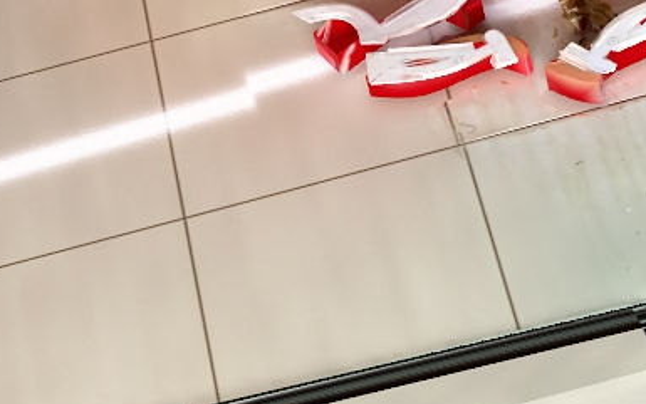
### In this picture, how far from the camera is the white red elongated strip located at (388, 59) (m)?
4.51

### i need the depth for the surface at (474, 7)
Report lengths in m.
4.57

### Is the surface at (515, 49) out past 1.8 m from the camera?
yes

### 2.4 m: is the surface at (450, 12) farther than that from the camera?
yes

